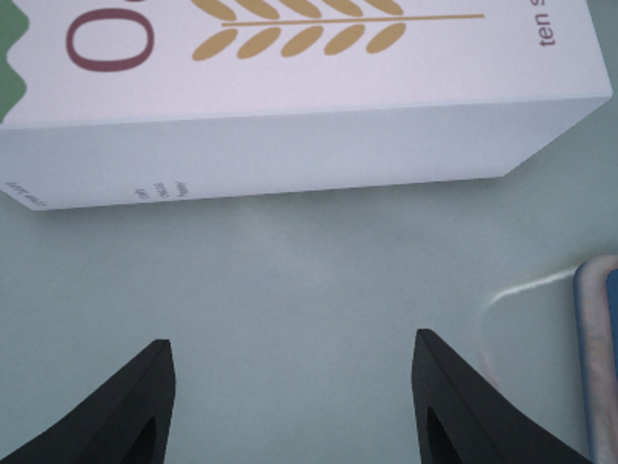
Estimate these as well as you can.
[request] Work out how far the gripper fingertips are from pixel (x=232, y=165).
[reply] 6.6 centimeters
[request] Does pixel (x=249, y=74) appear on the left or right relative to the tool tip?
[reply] left
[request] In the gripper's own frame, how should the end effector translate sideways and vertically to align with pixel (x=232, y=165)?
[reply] 2.0 centimeters left, 1.6 centimeters up
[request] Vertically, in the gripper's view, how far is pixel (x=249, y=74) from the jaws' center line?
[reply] 4.7 centimeters up
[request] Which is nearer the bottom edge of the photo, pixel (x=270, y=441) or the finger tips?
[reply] pixel (x=270, y=441)
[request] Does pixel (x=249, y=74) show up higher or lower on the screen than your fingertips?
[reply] higher
